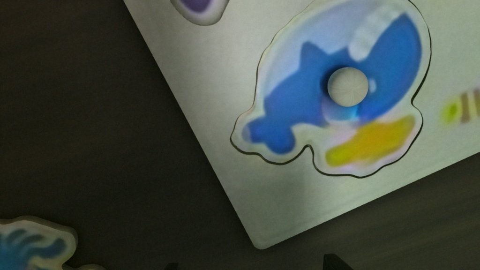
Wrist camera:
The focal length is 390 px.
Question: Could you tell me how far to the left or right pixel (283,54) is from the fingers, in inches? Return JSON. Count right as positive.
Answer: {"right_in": 0.5}

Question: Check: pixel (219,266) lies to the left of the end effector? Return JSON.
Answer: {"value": true}

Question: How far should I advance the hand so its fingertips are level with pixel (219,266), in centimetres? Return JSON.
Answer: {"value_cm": 4.5}

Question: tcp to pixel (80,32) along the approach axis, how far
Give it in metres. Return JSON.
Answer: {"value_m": 0.050}

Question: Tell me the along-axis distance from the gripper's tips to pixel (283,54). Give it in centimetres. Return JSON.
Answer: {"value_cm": 4.7}

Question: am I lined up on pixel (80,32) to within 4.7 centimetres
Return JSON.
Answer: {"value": false}

